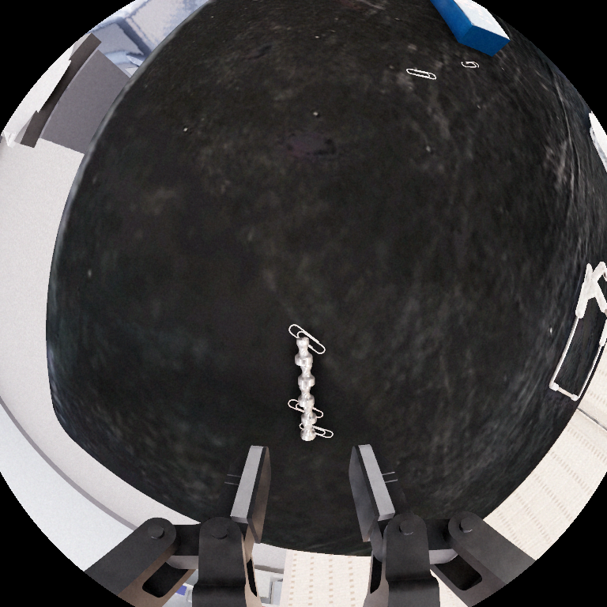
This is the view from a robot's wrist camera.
[request] please estimate depth for the spot at [78, 290]
No need to be exact. Don't use digits.
[reply] Fifteen centimetres
[request] What's the camera depth reading for the spot at [229, 50]? No need to be exact. Don't use digits.
[reply] Eleven centimetres
[request] What depth would a depth sensor at the camera report for the white wire stand located at [554, 387]? No need to be exact. Don't use digits.
[reply] Sixteen centimetres
[request] depth of the spot at [431, 92]
No need to be exact. Don't use digits.
[reply] Twelve centimetres
[request] Tell me the distance from the viewpoint to the spot at [272, 491]. No need to be exact. Don't use digits.
[reply] Eighteen centimetres
[request] please estimate depth for the spot at [295, 367]
No need to be exact. Don't use digits.
[reply] Fifteen centimetres
[request] How far apart are the white wire stand located at [554, 387] and the spot at [478, 234] in real space, point to point? No need to be exact. Don't use digits.
[reply] Twenty-two centimetres
